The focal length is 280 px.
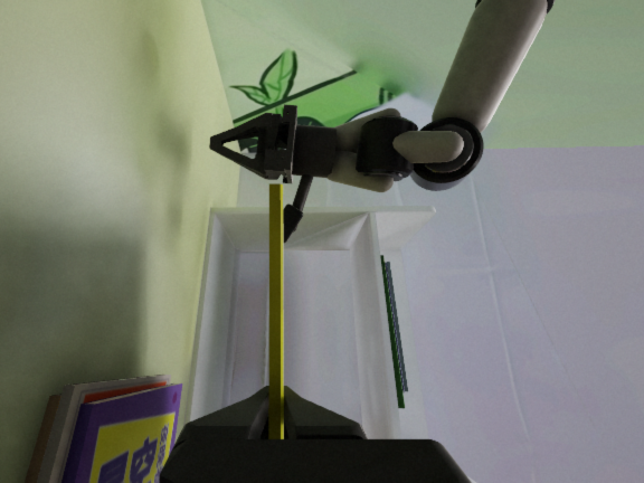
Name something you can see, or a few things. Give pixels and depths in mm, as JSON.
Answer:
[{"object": "yellow book", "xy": [275, 214], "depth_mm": 118}, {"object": "green picture book", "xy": [403, 405], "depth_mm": 388}]

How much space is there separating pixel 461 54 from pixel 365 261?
1.025ft

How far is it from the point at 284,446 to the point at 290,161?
9.88 inches

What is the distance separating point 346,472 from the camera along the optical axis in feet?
0.218

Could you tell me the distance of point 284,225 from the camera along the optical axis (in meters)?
0.314

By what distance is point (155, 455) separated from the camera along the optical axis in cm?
22.6

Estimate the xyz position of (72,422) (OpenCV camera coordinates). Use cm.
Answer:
(-14.6, 10.6, 14.5)

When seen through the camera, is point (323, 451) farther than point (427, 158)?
No

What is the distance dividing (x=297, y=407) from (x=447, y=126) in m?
0.285

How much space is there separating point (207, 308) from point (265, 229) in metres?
0.186

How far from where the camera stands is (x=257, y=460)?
2.59 inches

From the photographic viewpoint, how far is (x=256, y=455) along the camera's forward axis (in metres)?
0.067

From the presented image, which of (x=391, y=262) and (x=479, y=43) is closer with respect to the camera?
(x=479, y=43)

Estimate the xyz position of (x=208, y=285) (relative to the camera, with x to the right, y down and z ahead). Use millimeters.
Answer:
(-182, 71, 429)

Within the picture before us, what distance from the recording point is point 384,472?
0.067m

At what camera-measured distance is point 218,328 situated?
48.7 centimetres

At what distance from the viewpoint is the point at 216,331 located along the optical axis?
1.552ft

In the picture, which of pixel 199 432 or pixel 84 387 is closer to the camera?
pixel 199 432
